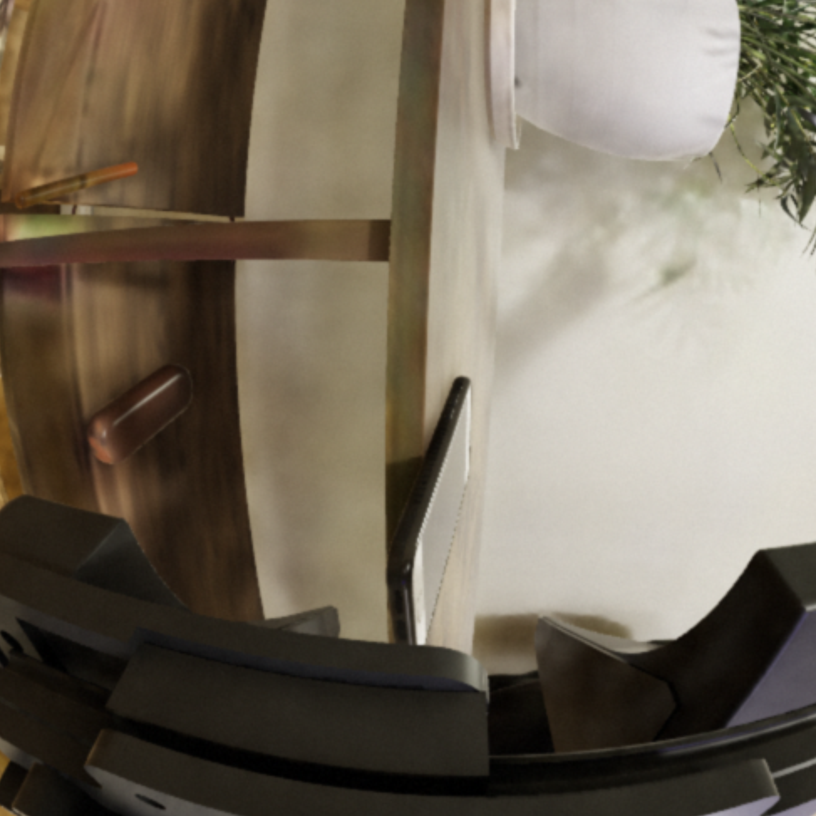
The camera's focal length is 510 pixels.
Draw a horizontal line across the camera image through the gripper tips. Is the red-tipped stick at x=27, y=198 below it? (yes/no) no
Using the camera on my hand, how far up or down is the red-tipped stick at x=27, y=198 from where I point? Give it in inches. 5.6 up
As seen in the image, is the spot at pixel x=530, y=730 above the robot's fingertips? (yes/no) no
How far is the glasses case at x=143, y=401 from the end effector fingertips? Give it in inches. 14.8
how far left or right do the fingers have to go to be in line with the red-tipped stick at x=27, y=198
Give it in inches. 11.3 left
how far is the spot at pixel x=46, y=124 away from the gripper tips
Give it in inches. 15.8
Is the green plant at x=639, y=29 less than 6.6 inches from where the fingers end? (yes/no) no
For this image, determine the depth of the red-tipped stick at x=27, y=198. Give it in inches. 9.8
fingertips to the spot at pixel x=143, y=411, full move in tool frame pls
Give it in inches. 10.9 left, 2.3 down, 9.7 forward
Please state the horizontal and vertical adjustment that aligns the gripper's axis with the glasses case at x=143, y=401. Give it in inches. 10.9 left, 1.9 down
